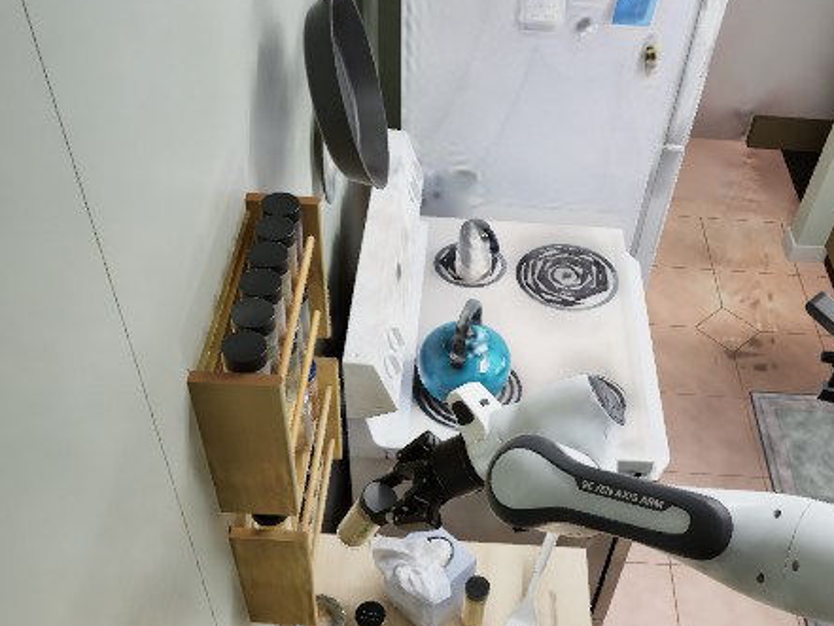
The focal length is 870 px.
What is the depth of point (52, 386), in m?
0.58
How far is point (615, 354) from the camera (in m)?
1.96
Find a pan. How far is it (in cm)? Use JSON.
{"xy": [356, 112], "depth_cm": 130.9}
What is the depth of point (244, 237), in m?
1.07
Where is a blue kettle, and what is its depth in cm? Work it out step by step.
Location: (490, 364)
Edges: (423, 385), (501, 336)
Span in the image = √((501 − 423)² + (385 − 336)²) = 92 px
True span ≈ 19.3 cm
Depth = focal length × true span ÷ span in the image = 870 × 19.3 ÷ 92 = 182.5 cm
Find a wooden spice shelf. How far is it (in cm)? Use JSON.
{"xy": [227, 415], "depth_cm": 91.9}
